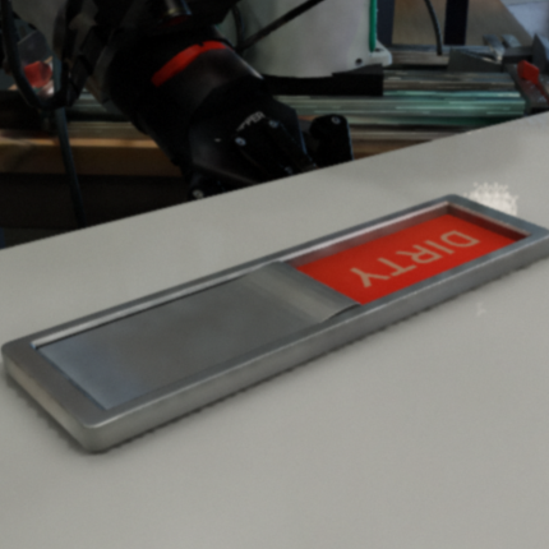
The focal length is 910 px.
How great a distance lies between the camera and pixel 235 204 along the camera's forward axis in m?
0.352

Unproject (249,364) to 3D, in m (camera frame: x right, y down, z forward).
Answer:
(-0.006, 0.023, 0.236)

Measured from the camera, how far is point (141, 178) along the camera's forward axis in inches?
33.22

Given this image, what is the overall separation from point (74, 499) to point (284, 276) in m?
0.102

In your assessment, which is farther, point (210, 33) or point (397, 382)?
point (210, 33)

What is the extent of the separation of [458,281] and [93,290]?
11.3 cm

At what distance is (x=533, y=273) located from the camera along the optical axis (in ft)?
0.974

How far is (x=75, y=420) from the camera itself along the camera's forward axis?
215 mm

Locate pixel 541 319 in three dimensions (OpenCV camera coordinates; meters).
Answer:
(0.080, 0.014, 0.269)

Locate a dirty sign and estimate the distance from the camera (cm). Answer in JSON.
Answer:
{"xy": [451, 235], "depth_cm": 31.8}

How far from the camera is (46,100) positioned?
47.8 cm

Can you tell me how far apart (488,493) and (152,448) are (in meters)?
0.077

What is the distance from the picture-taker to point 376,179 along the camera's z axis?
37.7 centimetres

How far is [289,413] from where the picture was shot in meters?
0.229

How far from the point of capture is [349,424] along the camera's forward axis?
22.4 cm

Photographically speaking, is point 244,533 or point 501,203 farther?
point 501,203

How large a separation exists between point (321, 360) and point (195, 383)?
0.039 m

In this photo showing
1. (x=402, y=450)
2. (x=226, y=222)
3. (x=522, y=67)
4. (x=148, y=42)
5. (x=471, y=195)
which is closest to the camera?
(x=402, y=450)
